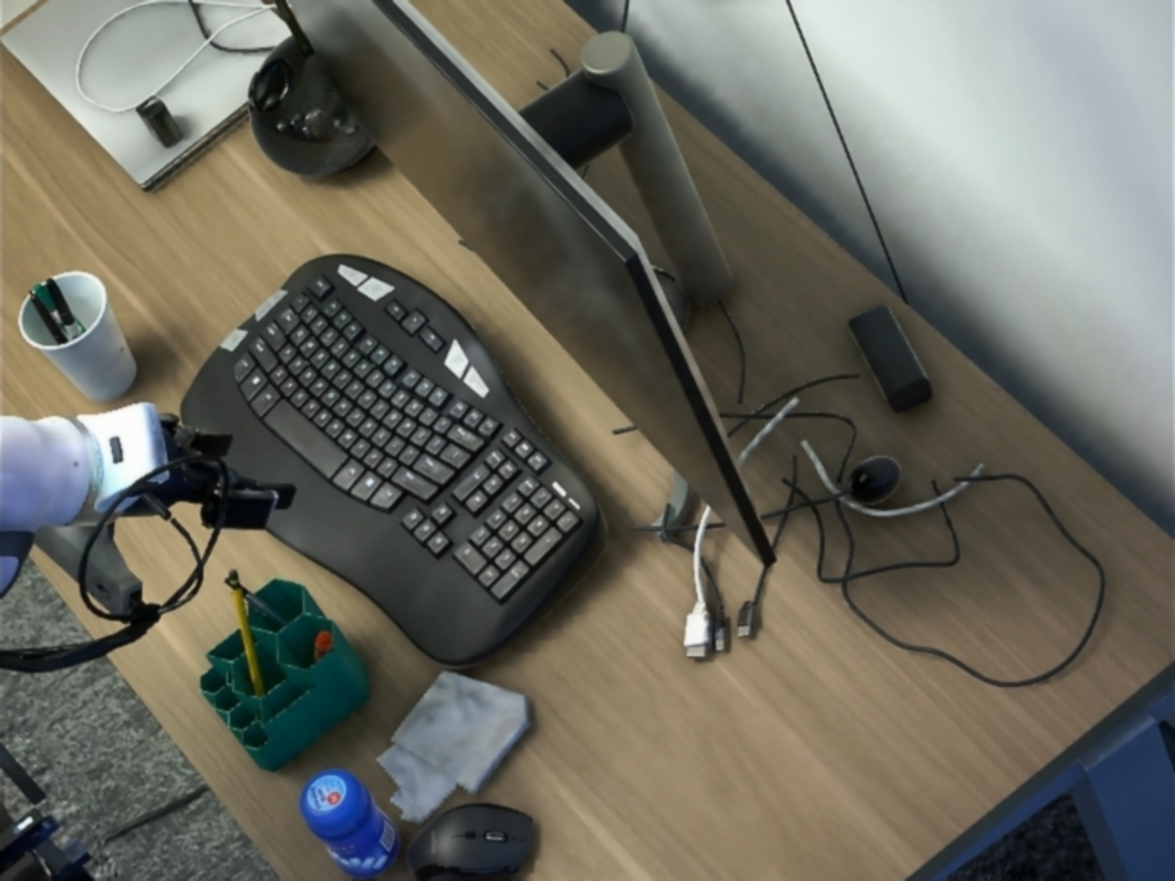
How wide is the gray cloth from the gripper's point of view? Tell me briefly.
Just about 0.13 m.
To grasp the black hub, what opening width is needed? Tell me briefly.
Looks like 0.04 m.
